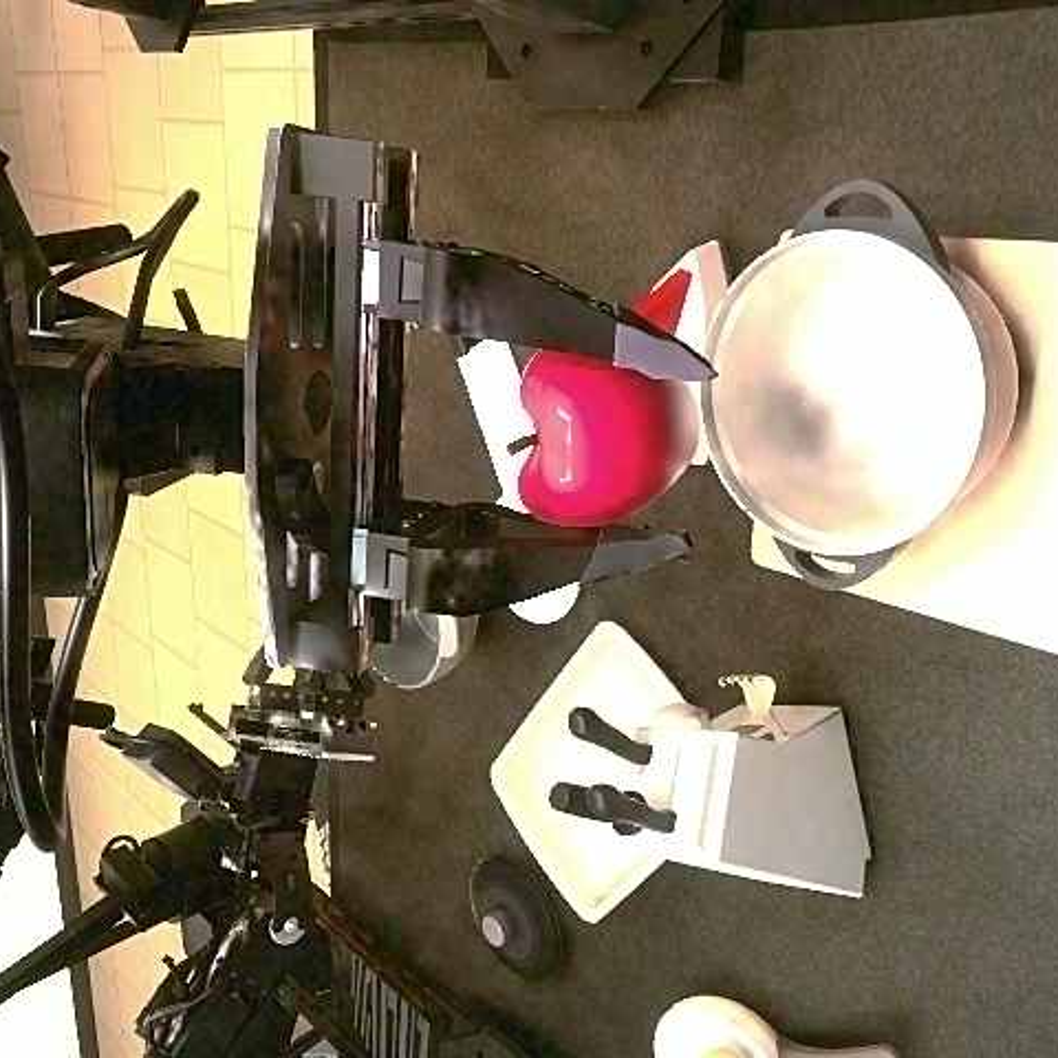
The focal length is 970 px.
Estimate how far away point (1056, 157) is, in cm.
43.6
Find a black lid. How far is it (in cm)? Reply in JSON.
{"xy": [521, 946], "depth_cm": 80.0}
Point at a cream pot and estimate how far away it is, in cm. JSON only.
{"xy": [862, 441], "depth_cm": 40.0}
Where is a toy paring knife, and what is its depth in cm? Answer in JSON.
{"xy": [583, 719], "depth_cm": 48.4}
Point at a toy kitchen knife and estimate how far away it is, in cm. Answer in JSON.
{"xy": [611, 801], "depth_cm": 45.8}
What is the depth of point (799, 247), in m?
0.35
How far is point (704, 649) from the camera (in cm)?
62.8
